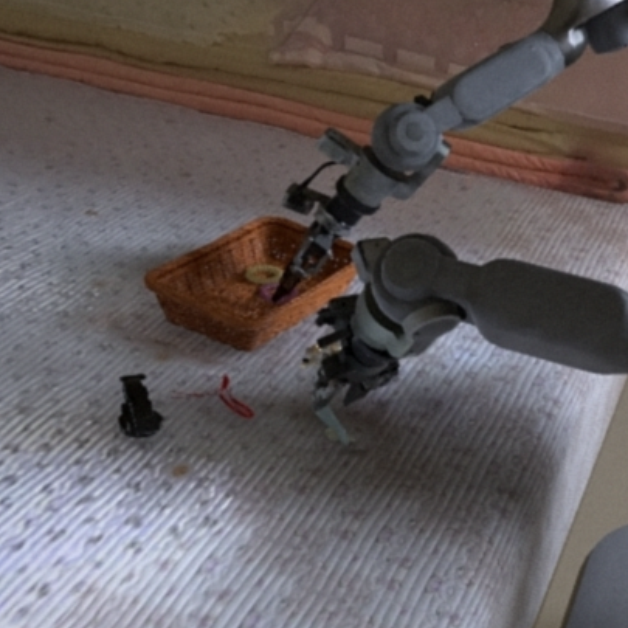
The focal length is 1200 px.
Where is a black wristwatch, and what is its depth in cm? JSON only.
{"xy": [143, 414], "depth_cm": 136.3}
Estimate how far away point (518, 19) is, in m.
2.398
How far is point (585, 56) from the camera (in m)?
2.326
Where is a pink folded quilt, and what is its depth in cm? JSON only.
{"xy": [81, 64], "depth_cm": 252.3}
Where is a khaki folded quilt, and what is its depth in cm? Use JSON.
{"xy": [61, 30], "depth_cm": 252.0}
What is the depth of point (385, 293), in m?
1.200
